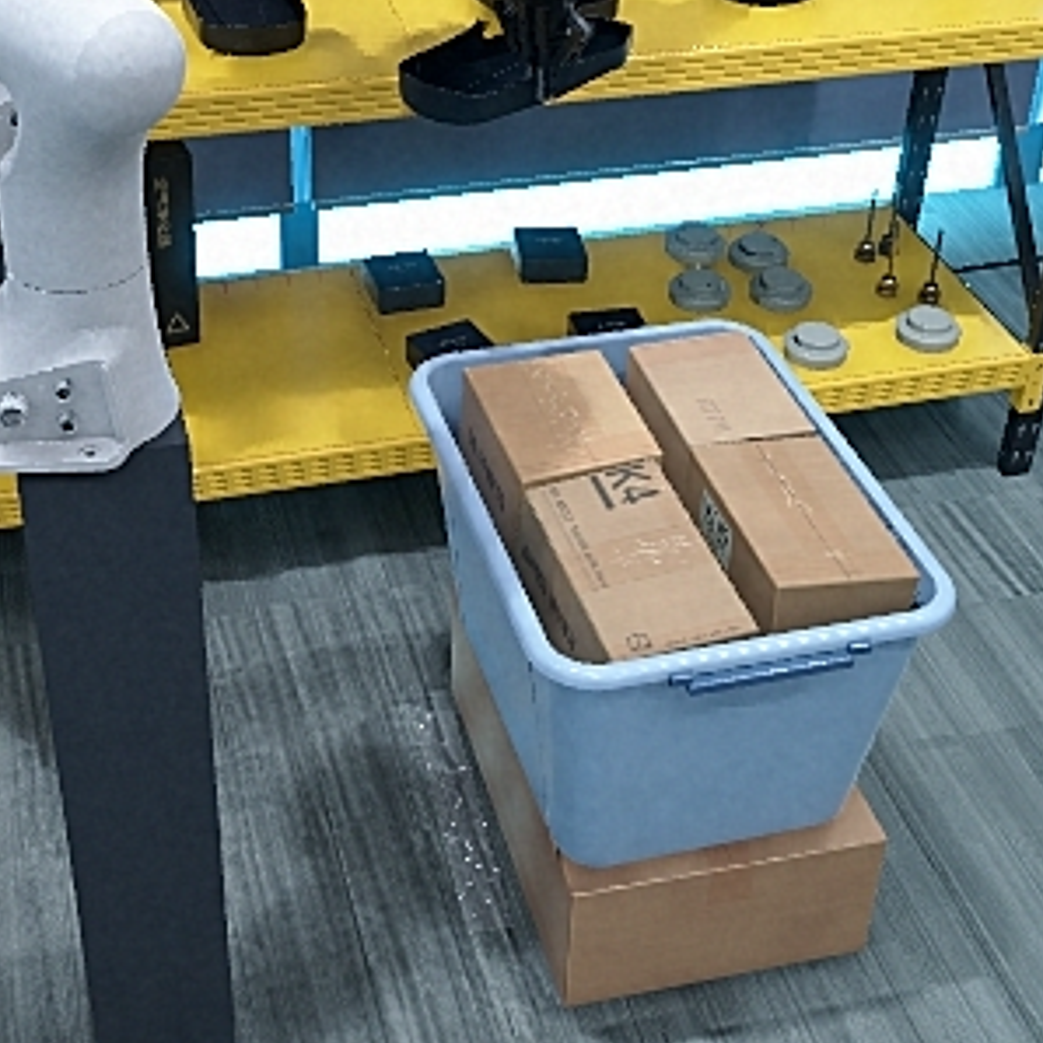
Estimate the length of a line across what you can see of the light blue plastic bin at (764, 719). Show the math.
Actual size ≈ 62.3 cm
Opposite edges: (644, 325), (759, 836)
Apparent size = sqrt((759 - 644)^2 + (836 - 325)^2) = 524 px
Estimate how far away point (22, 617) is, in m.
2.618
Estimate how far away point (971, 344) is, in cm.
284.8
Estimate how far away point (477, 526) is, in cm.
195.6
